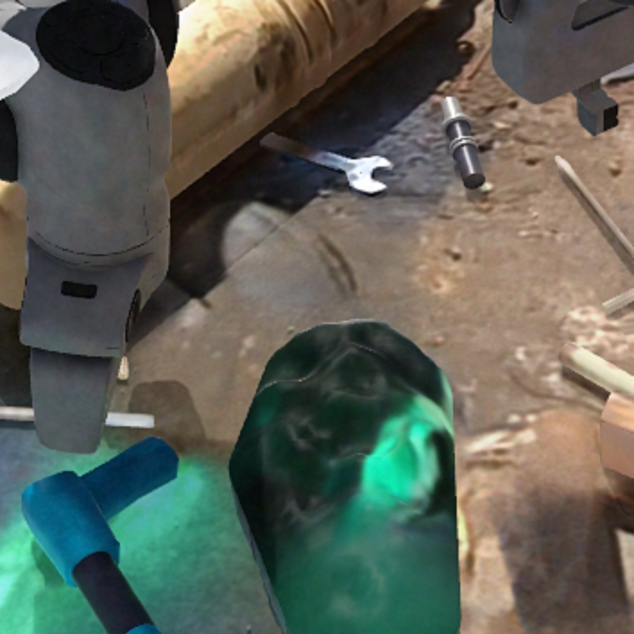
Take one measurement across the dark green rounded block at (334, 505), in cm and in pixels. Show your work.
Physical size: about 12.9 cm
Edge pixels: (236, 510), (456, 501)
Size in pixels = sqrt((456 - 236)^2 + (510 - 501)^2) = 220 px
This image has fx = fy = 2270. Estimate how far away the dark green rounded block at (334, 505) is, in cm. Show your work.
Depth = focal length * physical size / size in pixels = 2270 * 12.9 / 220 = 133.1 cm
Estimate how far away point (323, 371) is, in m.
1.379
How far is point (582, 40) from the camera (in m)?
1.141
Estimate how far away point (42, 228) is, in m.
1.355
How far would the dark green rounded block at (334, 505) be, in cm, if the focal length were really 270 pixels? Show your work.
Depth = focal length * physical size / size in pixels = 270 * 12.9 / 220 = 15.8 cm
